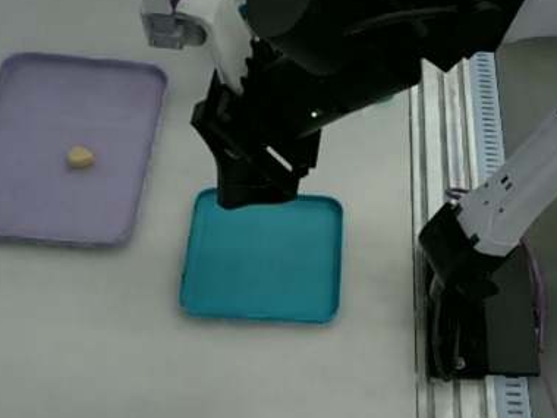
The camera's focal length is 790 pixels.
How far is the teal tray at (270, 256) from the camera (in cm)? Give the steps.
Real span ≈ 18.5 cm
Edge pixels: (186, 251), (341, 261)
Apparent span = √((341 - 186)² + (261 - 251)²) = 155 px
Distance = focal length × real span / apparent span = 790 × 18.5 / 155 = 94.3 cm
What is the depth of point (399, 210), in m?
1.019
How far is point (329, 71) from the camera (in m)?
0.515
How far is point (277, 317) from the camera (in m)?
0.900
